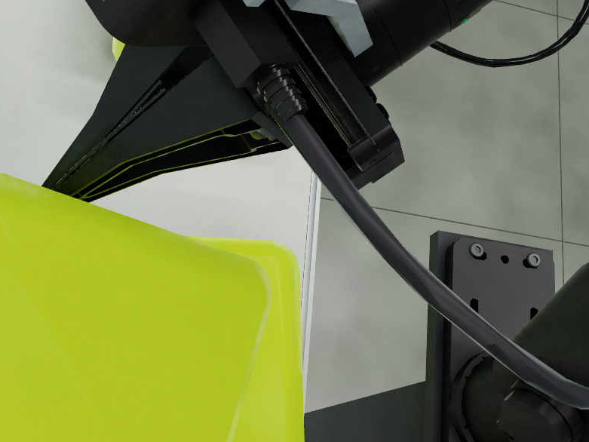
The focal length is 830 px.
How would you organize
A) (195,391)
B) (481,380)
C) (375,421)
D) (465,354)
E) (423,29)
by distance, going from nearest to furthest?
(423,29)
(195,391)
(481,380)
(465,354)
(375,421)

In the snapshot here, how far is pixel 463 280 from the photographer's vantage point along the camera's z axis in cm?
49.1

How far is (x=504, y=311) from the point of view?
0.493m

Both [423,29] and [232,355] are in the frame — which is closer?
[423,29]

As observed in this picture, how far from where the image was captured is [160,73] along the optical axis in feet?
0.768

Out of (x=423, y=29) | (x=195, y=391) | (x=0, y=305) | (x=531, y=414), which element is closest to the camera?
(x=0, y=305)

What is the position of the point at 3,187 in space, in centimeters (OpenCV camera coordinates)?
(-7.9, -0.9, 22.4)

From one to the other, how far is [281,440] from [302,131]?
244 mm

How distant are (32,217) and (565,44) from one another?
0.560 feet

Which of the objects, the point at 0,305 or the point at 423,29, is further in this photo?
the point at 423,29

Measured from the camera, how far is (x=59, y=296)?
0.759ft

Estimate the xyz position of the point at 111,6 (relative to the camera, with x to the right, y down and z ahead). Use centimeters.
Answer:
(-3.7, -4.3, 16.8)

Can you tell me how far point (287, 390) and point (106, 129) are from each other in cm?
19.1

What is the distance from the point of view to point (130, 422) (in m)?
0.252

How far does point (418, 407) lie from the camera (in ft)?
1.763

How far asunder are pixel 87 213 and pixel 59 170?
0.023 metres

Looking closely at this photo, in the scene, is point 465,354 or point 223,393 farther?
point 465,354

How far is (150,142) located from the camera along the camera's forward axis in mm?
239

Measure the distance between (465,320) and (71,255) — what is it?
0.377 feet

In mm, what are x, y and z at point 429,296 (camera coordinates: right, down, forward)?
(29, 16, 174)

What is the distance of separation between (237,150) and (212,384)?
78mm

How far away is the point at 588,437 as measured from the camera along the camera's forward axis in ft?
1.179

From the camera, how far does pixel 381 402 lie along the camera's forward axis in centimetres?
59.9
